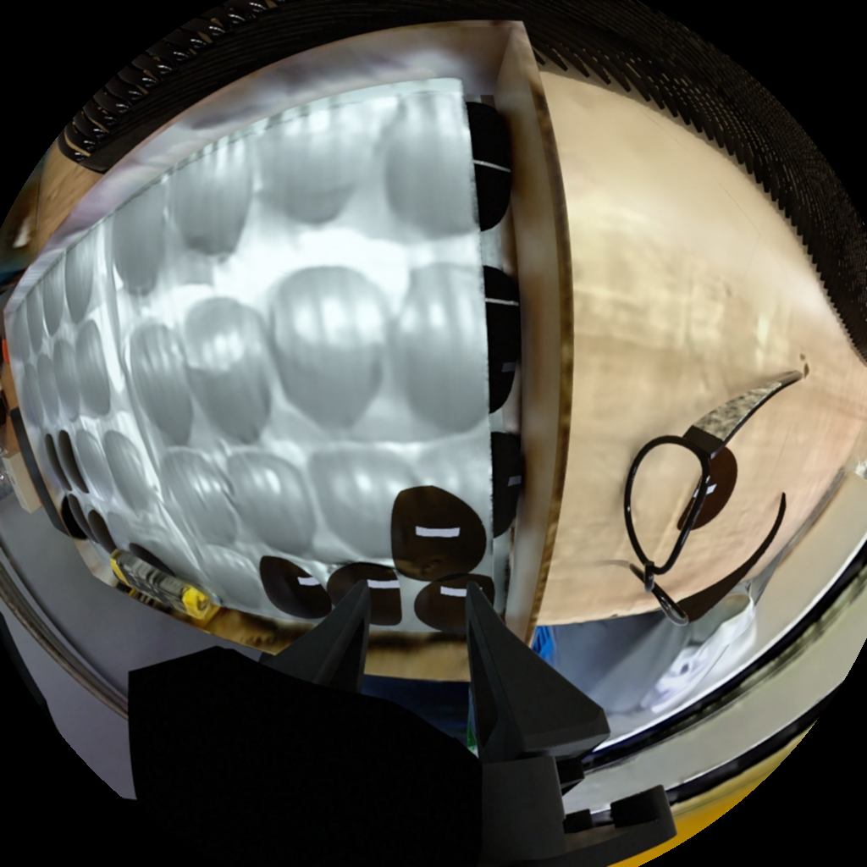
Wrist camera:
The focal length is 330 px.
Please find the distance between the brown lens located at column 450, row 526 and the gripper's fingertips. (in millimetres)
about 33 mm
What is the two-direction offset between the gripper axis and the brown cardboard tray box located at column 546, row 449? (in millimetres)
right: 43 mm, up: 58 mm
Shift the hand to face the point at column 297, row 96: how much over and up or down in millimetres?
left: 45 mm, up: 193 mm
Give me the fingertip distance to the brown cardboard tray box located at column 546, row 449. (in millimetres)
about 73 mm
